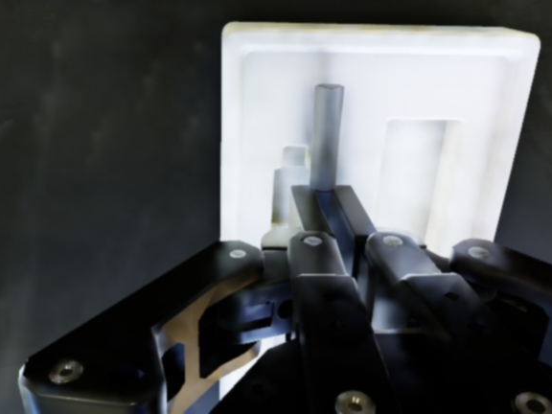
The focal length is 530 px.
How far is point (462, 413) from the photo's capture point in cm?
8.3

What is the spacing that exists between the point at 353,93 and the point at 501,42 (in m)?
0.043

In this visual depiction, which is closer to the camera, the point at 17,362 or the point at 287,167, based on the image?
the point at 287,167

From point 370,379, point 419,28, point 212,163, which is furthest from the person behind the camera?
point 212,163

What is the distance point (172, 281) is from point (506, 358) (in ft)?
0.205

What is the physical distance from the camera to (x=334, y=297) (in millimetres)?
100

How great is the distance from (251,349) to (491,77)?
0.352 feet

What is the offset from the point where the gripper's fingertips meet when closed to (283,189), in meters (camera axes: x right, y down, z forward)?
(-0.011, -0.008, 0.005)

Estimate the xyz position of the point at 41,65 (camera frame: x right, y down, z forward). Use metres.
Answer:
(-0.074, -0.045, 0.164)

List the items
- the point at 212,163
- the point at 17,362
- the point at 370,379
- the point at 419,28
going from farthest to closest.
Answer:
the point at 17,362
the point at 212,163
the point at 419,28
the point at 370,379

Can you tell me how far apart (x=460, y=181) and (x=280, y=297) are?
0.277ft

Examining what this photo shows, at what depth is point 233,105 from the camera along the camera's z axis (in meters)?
0.157

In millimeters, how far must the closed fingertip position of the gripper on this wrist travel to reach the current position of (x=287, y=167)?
18

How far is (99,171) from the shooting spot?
180mm

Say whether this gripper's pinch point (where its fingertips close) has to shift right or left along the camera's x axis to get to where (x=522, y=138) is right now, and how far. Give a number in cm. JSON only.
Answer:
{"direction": "right", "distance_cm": 7.1}

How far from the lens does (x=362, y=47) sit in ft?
0.503

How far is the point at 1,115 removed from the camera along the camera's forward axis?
169 mm

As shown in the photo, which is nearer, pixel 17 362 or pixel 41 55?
pixel 41 55

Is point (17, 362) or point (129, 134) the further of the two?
point (17, 362)

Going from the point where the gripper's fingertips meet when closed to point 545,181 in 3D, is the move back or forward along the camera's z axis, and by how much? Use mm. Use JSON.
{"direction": "forward", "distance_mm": 23}

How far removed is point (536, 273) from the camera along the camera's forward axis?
0.118 meters

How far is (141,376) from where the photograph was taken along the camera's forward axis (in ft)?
0.279

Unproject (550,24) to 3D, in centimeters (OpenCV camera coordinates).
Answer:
(8.6, -5.8, 17.5)

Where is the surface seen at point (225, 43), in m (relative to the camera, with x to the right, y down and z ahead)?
(-0.014, -0.046, 0.149)

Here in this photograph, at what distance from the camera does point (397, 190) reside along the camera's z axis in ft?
0.622

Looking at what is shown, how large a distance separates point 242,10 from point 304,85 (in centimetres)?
3.1

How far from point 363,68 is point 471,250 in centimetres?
6.4
